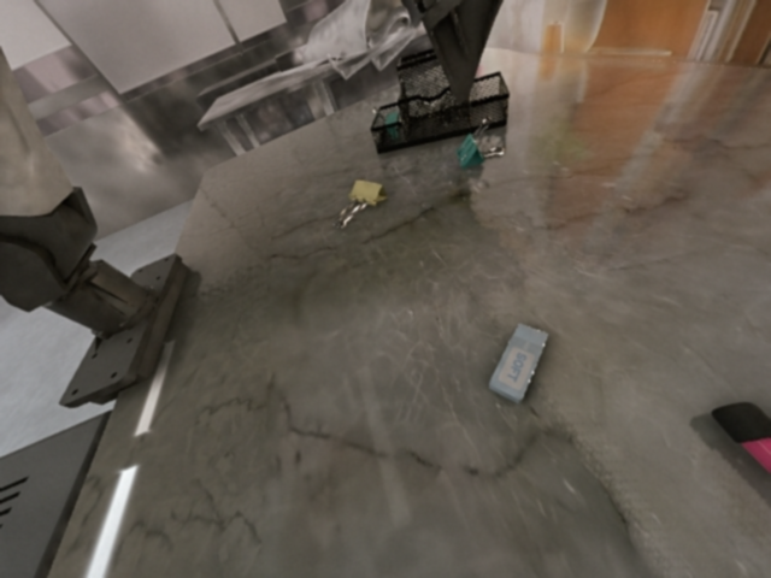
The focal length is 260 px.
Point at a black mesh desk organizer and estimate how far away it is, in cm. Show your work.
Position in the image: (499, 121)
Edges: (426, 50), (446, 139)
Size in pixels = sqrt((446 - 426)^2 + (139 - 50)^2) = 91 px
True size ≈ 14.5 cm
Distance = focal length * true size / size in pixels = 260 * 14.5 / 91 = 41.4 cm
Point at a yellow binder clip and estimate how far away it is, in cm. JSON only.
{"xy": [362, 189], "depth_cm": 35.7}
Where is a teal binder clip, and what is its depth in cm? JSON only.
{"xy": [470, 152], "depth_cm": 33.7}
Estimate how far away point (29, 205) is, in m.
0.196
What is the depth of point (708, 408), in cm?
13.8
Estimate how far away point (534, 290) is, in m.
0.208
